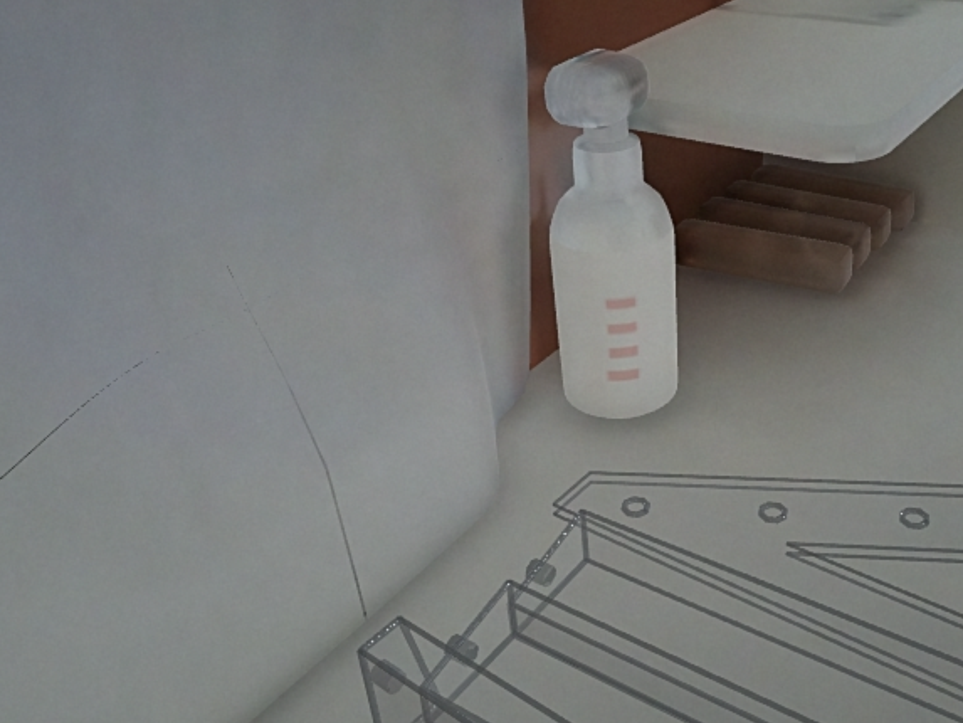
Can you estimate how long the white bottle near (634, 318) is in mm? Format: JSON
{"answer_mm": 98}
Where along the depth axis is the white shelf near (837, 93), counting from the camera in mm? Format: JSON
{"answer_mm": 333}
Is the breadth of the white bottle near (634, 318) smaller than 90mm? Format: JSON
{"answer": true}
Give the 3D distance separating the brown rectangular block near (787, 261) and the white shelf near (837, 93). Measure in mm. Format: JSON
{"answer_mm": 107}
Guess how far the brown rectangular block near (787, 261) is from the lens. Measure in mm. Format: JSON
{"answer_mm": 428}
